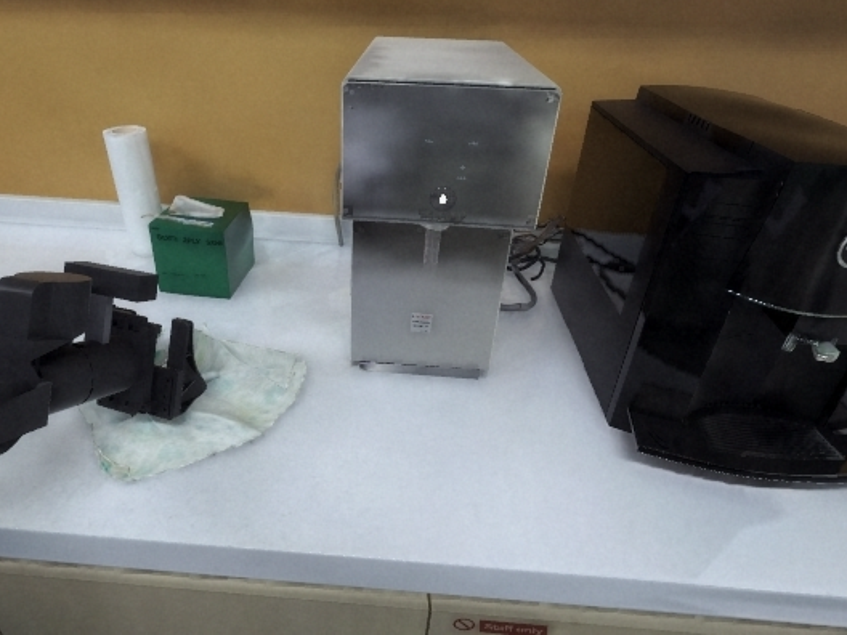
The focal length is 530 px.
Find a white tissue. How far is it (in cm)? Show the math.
Location: (194, 209)
Edge pixels: (171, 204), (224, 210)
Size in the image = sqrt((224 - 171)**2 + (210 - 204)**2) = 53 px
Actual size ~ 7.9 cm
Depth = focal length * actual size / size in the image = 530 * 7.9 / 53 = 79.0 cm
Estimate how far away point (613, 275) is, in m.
0.628
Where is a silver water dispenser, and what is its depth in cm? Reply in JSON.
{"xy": [430, 177], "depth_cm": 46.3}
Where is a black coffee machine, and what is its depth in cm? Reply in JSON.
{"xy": [748, 260], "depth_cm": 48.0}
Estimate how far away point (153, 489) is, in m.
0.523
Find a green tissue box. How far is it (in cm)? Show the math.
Location: (217, 242)
Edge pixels: (152, 248), (253, 248)
Size in the image = 253 - 152 = 101 px
Actual size ~ 15.5 cm
Depth = focal length * actual size / size in the image = 530 * 15.5 / 101 = 81.3 cm
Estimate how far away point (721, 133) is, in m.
0.539
